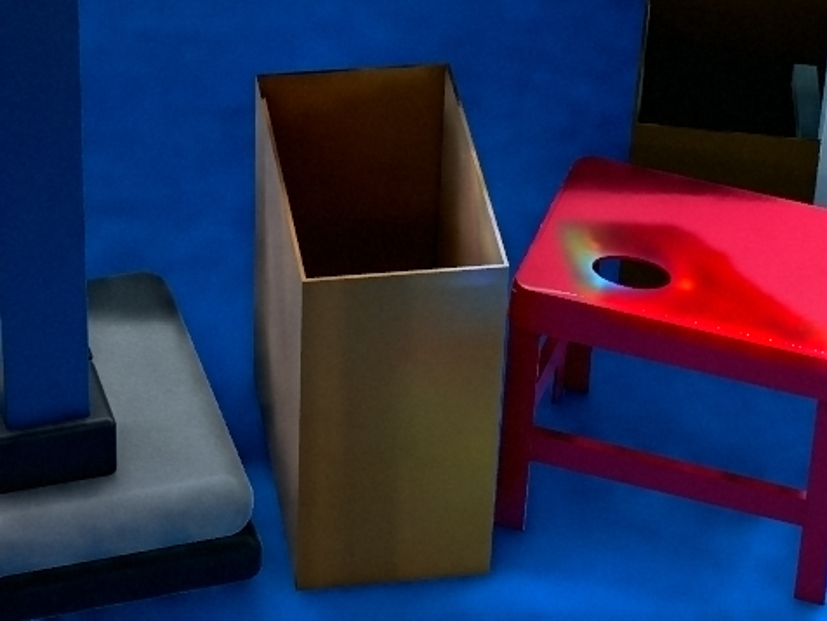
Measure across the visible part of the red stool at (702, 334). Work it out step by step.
True size: about 39.4 cm
Edge pixels: (667, 493), (735, 188)
Size in the image = sqrt((735 - 667)^2 + (493 - 188)^2) = 312 px
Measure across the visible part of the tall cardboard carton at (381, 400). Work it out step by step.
True size: about 64.7 cm
Edge pixels: (381, 66), (381, 582)
Size in the image = 582 - 66 = 516 px
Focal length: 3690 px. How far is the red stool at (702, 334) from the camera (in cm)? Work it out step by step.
Depth = focal length * true size / size in the image = 3690 * 39.4 / 312 = 466.0 cm
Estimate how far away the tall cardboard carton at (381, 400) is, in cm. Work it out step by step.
Depth = focal length * true size / size in the image = 3690 * 64.7 / 516 = 462.7 cm
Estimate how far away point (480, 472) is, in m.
4.53
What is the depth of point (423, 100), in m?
4.68
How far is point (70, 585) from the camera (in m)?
4.44
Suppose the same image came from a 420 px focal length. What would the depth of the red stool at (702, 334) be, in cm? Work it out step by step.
Depth = focal length * true size / size in the image = 420 * 39.4 / 312 = 53.0 cm
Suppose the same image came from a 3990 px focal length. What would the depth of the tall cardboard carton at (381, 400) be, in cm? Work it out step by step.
Depth = focal length * true size / size in the image = 3990 * 64.7 / 516 = 500.3 cm
